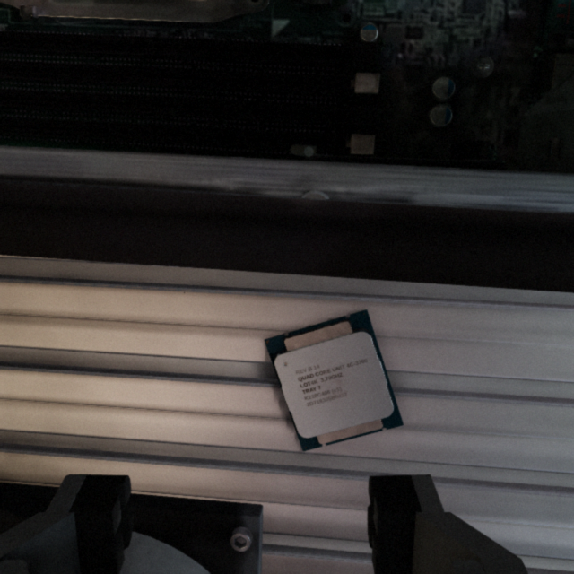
**Question:** Along the direction of approach, how far does the cpu at x=360, y=402 lie ahead of the tips? Give it in inches.
**Answer:** 4.5

**Question:** Need the left-right offset of the point at x=208, y=356 wrt the fingertips. Give it in inches.
**Answer:** left: 1.0

**Question:** Could you work out how far sideways the hand must move to line up with the cpu at x=360, y=402? Give it in inches.
**Answer:** right: 1.6

**Question:** Determine whether the point at x=216, y=435 is within 13 inches of the end-effector fingertips. Reply YES or NO.
**Answer:** YES

**Question:** left or right to line up w/ the point at x=556, y=457?
**Answer:** right

**Question:** How far away from the viewer does the point at x=556, y=457 sit? Give it in inches.
**Answer:** 11.4

